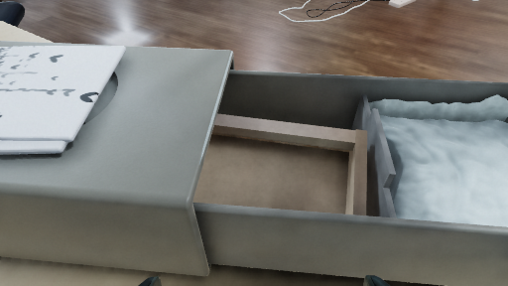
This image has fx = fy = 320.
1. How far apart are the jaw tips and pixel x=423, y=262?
About 0.093 m straight-line.
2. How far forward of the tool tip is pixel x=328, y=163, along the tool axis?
Approximately 0.100 m.
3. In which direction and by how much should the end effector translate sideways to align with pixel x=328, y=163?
0.041 m to the right.
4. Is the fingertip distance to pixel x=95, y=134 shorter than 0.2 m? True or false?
true
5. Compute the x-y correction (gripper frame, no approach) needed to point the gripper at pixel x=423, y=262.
Move the gripper 0.075 m to the right and 0.028 m down.
